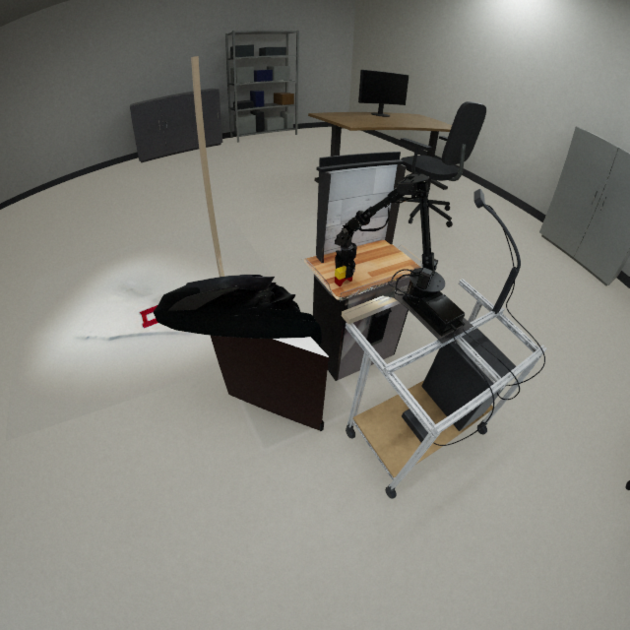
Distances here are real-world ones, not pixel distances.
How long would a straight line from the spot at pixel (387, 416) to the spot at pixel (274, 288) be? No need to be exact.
~25 inches
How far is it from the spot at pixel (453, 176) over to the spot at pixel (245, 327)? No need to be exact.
~90 inches
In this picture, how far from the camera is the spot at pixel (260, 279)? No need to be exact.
~44 inches
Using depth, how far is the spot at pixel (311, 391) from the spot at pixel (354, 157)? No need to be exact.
~32 inches
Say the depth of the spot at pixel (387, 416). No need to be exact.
~46 inches
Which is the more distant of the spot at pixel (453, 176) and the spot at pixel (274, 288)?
the spot at pixel (453, 176)
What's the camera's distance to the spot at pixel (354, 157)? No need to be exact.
~41 inches
